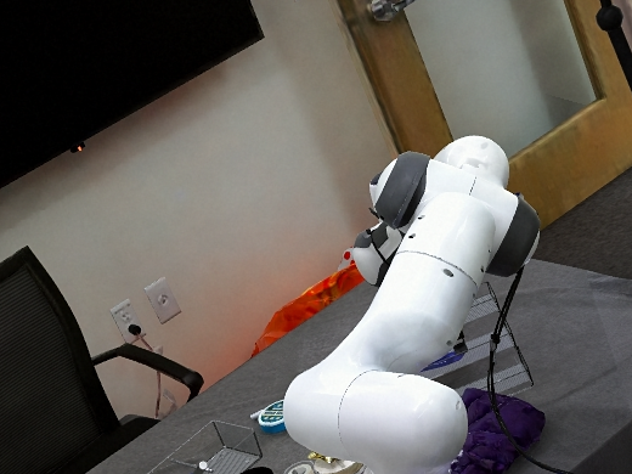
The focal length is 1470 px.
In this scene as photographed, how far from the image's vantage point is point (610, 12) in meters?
2.204

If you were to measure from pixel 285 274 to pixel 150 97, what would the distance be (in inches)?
28.93

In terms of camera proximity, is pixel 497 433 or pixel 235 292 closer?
pixel 497 433

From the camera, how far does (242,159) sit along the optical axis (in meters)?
4.219

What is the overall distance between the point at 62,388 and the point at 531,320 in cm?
130.5

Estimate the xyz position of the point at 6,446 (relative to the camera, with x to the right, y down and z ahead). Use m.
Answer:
(-0.713, 0.483, 3.389)

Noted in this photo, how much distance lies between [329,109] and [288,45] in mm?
237

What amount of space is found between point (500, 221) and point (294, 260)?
2.525 metres

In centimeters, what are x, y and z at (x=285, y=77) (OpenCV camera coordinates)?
(-9.0, -46.3, 425.8)

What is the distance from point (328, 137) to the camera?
171.81 inches

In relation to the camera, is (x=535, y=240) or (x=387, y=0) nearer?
(x=535, y=240)

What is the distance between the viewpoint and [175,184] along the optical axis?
411.7 cm

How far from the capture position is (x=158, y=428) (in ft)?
9.226

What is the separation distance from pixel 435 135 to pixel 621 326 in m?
1.936

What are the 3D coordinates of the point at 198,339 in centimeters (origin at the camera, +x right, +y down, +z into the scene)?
(-33.7, 29.5, 422.1)

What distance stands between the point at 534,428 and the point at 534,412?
25 millimetres

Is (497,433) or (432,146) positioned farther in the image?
(432,146)

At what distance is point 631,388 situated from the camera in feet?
7.552

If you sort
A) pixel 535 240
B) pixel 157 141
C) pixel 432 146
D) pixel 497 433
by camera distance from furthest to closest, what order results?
1. pixel 432 146
2. pixel 157 141
3. pixel 497 433
4. pixel 535 240

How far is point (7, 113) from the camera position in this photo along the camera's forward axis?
3.703 meters

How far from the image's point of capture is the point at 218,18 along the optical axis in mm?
3980

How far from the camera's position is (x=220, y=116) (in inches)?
163.93

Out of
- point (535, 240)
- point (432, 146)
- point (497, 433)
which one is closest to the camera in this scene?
point (535, 240)
